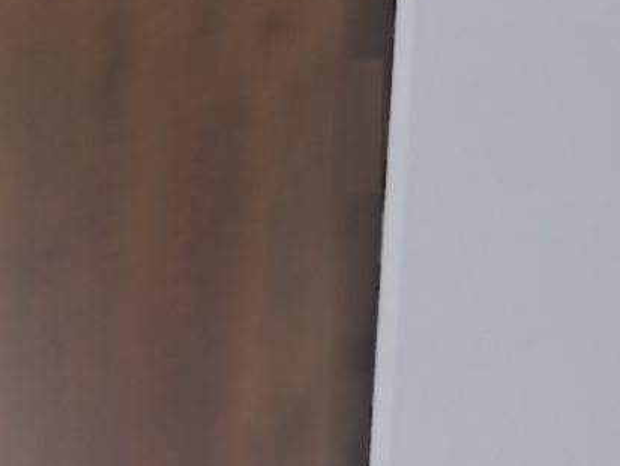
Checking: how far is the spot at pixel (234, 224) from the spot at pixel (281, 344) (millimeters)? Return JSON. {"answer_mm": 23}
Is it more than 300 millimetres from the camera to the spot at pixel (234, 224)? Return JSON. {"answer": true}
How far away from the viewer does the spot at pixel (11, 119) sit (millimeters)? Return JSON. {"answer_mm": 457}
